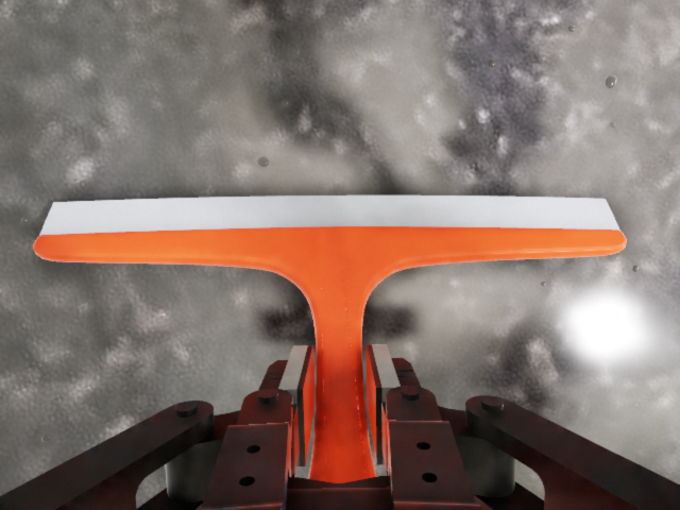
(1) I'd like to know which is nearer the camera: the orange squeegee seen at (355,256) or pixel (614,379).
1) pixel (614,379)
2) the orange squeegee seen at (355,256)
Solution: 2
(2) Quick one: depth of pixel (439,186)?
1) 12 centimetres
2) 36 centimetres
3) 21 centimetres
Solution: 3
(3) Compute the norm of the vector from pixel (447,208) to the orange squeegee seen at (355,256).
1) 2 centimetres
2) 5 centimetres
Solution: 2
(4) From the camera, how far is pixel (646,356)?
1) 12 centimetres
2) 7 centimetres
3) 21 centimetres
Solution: 3
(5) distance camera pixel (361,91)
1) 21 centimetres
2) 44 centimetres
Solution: 1
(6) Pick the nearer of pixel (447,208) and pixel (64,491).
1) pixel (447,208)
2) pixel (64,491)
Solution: 2
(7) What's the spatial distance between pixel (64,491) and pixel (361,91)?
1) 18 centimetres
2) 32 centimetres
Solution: 1
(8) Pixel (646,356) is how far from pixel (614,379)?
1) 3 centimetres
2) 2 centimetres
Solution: 2
